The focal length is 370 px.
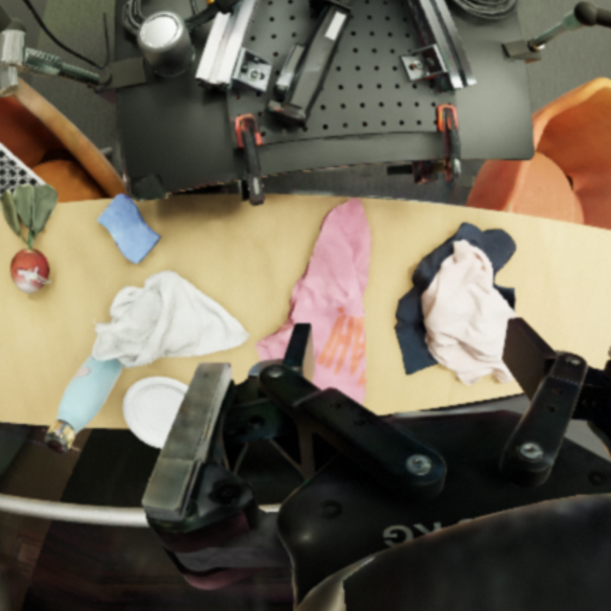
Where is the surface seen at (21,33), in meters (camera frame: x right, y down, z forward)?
(-0.258, -0.234, 0.201)

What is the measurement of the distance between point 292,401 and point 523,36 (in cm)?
199.5

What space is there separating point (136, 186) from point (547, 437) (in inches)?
18.48

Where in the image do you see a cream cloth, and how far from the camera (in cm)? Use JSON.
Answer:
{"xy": [468, 306], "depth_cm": 66.3}

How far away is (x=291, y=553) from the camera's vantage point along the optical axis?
0.06m

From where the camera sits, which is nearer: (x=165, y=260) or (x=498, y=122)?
(x=498, y=122)

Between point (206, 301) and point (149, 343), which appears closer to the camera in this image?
point (149, 343)

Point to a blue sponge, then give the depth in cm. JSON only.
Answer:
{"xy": [142, 240], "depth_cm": 58.1}

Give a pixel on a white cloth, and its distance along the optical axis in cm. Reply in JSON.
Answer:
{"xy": [141, 318], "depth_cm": 59.8}

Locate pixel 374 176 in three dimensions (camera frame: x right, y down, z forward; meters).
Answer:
(0.259, -0.496, 1.361)

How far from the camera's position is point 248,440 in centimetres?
11.5

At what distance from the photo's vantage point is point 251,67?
0.38m

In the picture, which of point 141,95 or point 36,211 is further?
point 36,211

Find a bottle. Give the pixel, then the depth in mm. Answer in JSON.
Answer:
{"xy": [95, 383], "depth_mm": 524}

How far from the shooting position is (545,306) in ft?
2.57

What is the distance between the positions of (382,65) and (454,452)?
478 mm

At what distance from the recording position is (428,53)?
0.39 meters

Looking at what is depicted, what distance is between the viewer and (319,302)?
65.6cm

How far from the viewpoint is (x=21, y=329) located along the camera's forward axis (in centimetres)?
60.4

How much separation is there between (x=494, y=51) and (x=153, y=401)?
33.96 inches

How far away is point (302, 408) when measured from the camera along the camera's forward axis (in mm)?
92
